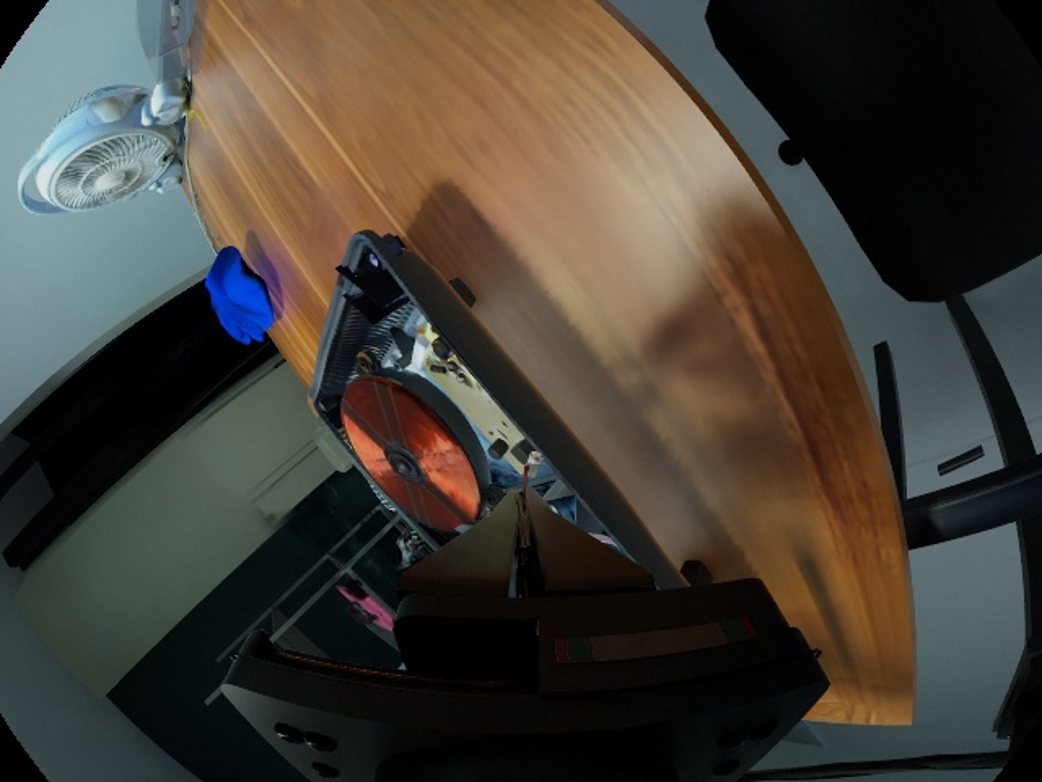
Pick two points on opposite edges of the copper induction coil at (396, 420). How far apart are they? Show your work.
True size ≈ 14.2 cm
Opposite edges: (356, 368), (473, 519)
Apparent size = sqrt((473 - 356)^2 + (519 - 368)^2) = 191 px
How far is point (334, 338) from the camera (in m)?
0.27
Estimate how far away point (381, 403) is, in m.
0.28
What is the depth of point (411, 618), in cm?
6.2
